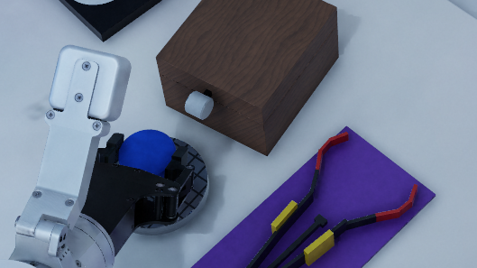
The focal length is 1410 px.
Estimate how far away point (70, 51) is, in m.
0.887
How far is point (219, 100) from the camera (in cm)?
109.4
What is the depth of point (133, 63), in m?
1.182
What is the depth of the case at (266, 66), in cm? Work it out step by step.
Actual size ≈ 11.7 cm
Edge pixels: (191, 12), (309, 97)
Size in the image = sqrt((309 - 191)^2 + (97 - 12)^2) = 145 px
Depth = focal length * actual size / size in the image = 1410 * 11.7 / 145 = 113.8 cm
